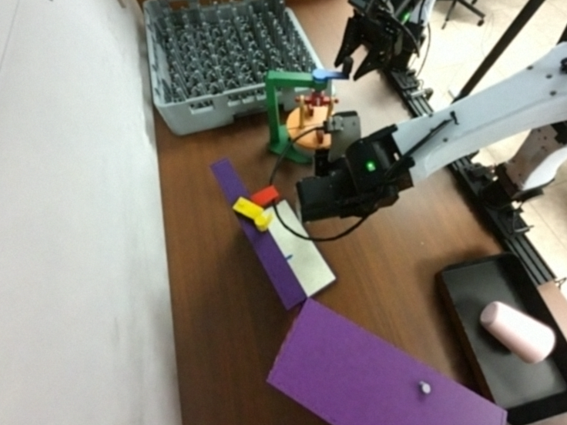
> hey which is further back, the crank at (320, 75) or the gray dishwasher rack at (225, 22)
The gray dishwasher rack.
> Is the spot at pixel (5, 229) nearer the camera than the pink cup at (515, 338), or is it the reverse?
The spot at pixel (5, 229).
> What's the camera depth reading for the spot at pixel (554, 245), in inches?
47.9 inches.
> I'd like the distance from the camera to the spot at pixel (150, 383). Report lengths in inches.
16.2 inches.
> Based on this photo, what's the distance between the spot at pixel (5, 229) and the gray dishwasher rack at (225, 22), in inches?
36.7 inches.
